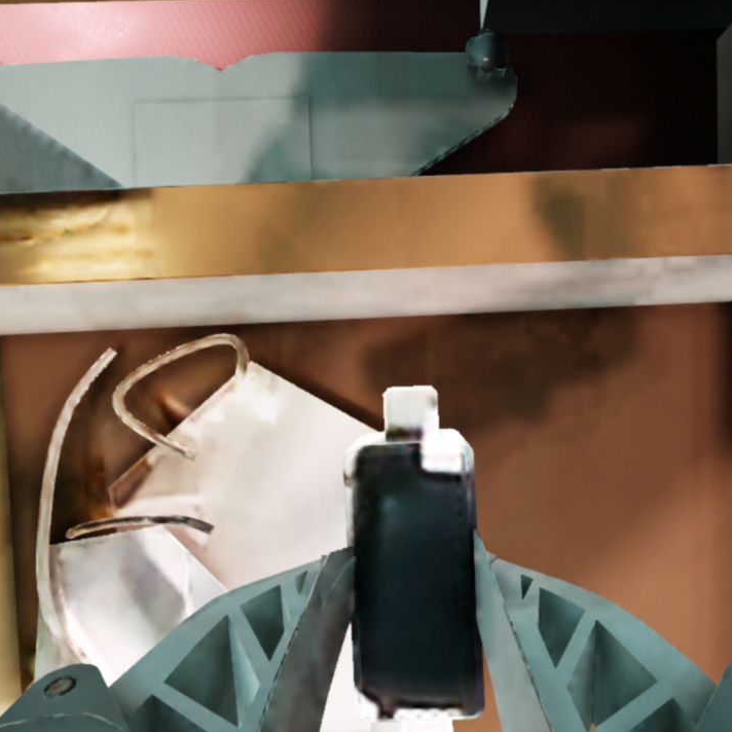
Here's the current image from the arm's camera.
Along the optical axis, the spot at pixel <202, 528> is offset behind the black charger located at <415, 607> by 79 mm.
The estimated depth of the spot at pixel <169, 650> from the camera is 72 mm.
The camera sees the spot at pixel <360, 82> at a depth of 766 mm.
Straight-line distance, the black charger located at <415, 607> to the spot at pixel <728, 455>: 165 mm.
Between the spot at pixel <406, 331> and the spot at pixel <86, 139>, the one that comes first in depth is the spot at pixel <406, 331>.
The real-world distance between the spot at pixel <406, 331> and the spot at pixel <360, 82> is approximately 689 mm.
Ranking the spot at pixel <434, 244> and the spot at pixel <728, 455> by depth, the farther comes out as the spot at pixel <728, 455>.
